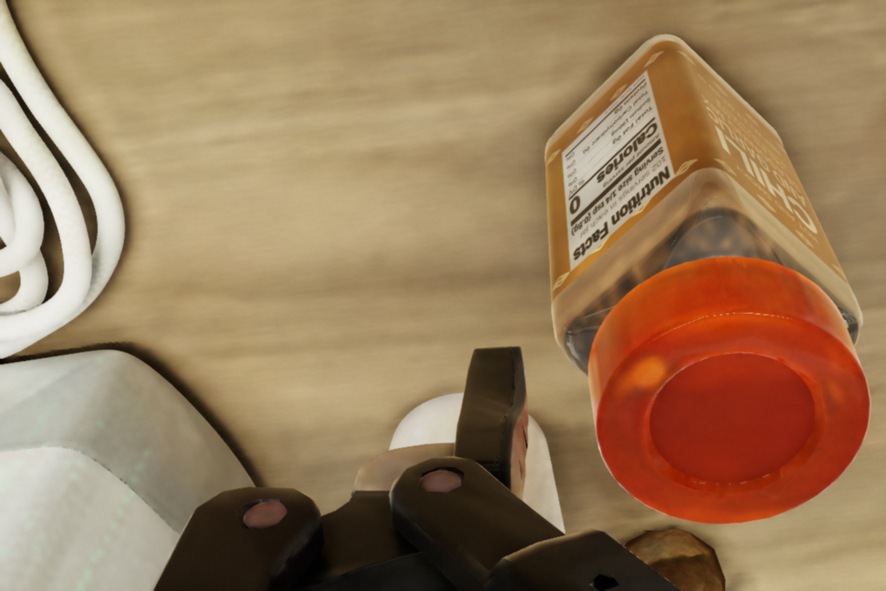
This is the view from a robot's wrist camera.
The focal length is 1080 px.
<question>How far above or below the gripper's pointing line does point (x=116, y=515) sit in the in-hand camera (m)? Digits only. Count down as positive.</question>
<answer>0.060</answer>
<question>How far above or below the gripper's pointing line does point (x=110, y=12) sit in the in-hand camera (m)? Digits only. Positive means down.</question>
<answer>-0.046</answer>
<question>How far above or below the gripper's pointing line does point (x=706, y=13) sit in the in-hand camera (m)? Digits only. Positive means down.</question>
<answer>-0.046</answer>
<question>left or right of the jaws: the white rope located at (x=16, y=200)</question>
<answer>left</answer>
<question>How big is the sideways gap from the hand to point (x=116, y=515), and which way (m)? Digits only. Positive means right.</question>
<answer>-0.129</answer>
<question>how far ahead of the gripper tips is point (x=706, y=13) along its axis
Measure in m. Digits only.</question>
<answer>0.094</answer>
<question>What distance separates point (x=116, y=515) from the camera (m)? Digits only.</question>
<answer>0.244</answer>
